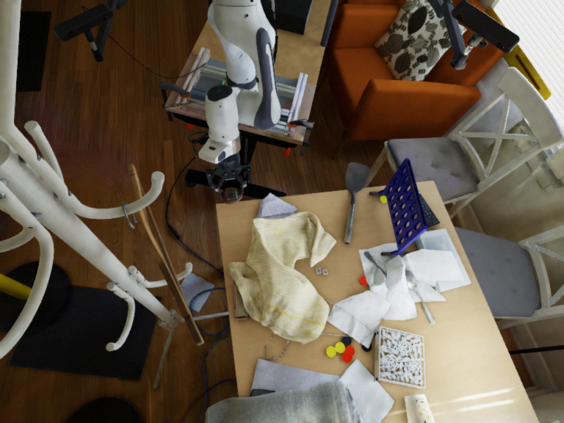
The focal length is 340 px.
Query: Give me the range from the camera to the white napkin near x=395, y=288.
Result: 116 cm
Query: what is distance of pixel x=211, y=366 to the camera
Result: 168 cm
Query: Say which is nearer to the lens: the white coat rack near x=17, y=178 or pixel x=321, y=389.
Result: the white coat rack near x=17, y=178
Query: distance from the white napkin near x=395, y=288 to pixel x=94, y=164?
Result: 189 cm
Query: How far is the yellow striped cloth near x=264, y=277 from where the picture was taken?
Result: 105 cm
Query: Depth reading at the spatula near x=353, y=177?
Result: 135 cm
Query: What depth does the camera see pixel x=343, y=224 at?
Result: 128 cm
